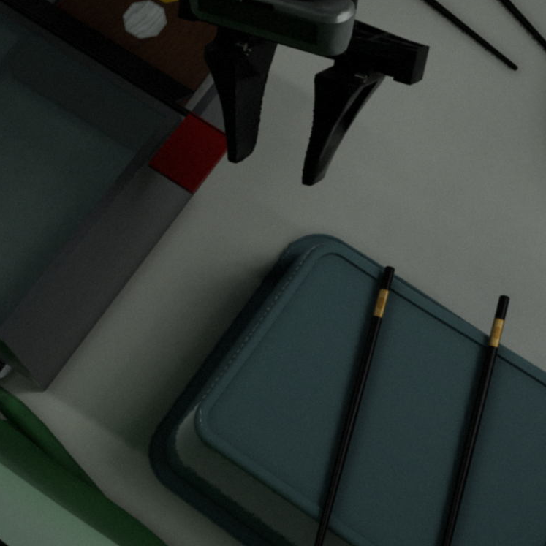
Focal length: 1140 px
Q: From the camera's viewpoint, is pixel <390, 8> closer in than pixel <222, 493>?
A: No.
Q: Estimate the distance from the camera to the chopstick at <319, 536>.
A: ~72.0 centimetres.
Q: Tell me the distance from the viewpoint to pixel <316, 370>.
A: ~76.1 centimetres.
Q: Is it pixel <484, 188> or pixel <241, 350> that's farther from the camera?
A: Pixel <484, 188>.
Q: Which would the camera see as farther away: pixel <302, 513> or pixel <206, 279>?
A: Pixel <206, 279>.
